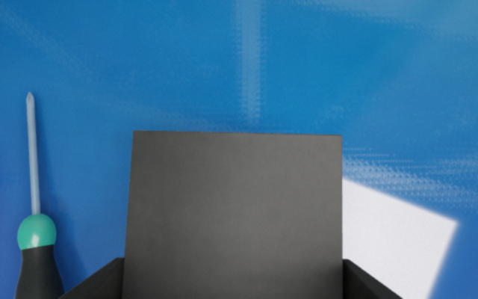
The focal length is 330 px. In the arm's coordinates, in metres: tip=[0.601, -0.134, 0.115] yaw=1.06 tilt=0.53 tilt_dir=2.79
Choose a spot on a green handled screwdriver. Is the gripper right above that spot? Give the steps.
Green handled screwdriver: at (38, 247)
Spot straight below the gripper: (242, 240)
Gap right in the picture: about -0.105 m
Gap up in the picture: about -0.006 m
Picture right, in the arm's axes = (cos(yaw), sin(yaw)) = (cos(1.06), sin(1.06)) = (0.489, 0.872)
Picture up, in the arm's axes = (-sin(yaw), cos(yaw)) = (-0.872, 0.489)
Move = gap right * picture right + gap up * picture up = -0.105 * (0.489, 0.872) + (-0.006) * (-0.872, 0.489) = (-0.046, -0.094) m
New position = tip + move = (0.601, -0.134) + (-0.046, -0.094) = (0.555, -0.228) m
Length of the move = sqrt((-0.046)^2 + (-0.094)^2) = 0.105 m
Lined up (within 0.02 m)? 0.105 >= 0.02, so no
